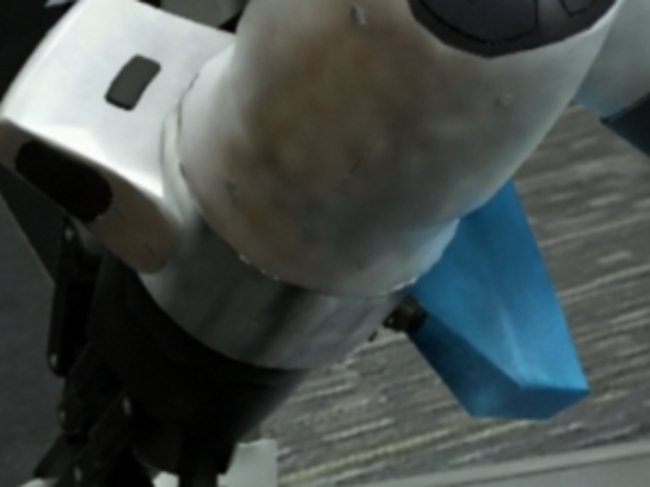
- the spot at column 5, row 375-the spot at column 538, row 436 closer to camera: the spot at column 5, row 375
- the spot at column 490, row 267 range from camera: 0.98 meters
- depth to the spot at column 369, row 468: 2.92 meters
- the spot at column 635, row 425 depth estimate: 3.00 meters
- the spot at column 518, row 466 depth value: 2.93 meters
